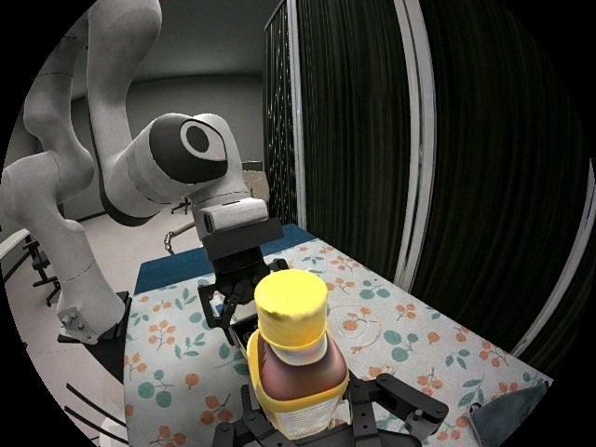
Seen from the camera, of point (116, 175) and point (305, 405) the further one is point (116, 175).
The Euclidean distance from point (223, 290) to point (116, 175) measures 199 mm.
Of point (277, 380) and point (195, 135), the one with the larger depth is point (195, 135).
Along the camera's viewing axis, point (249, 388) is 113 mm out.
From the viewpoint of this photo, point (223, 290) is 257 mm away.
